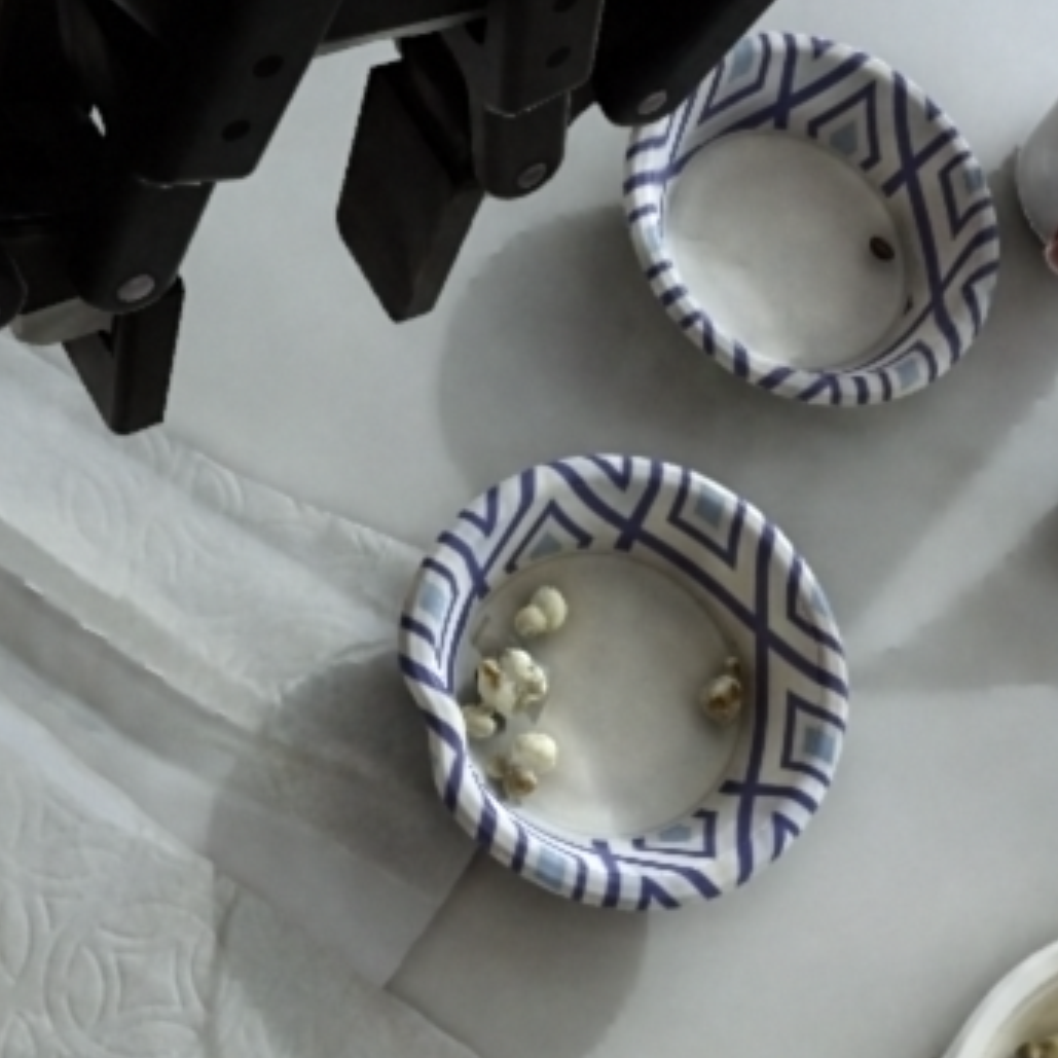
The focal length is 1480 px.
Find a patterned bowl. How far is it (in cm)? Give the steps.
Location: (621, 692)
Edge pixels: (561, 459), (696, 903)
Span in the image = √((696 − 561)² + (903 − 459)²) = 464 px
Actual span ≈ 15.1 cm
Distance from the camera = focal length × actual span / span in the image = 1480 × 15.1 / 464 = 48.2 cm
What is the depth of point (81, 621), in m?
0.46
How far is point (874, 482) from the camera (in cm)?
56.3
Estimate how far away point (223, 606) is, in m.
0.48
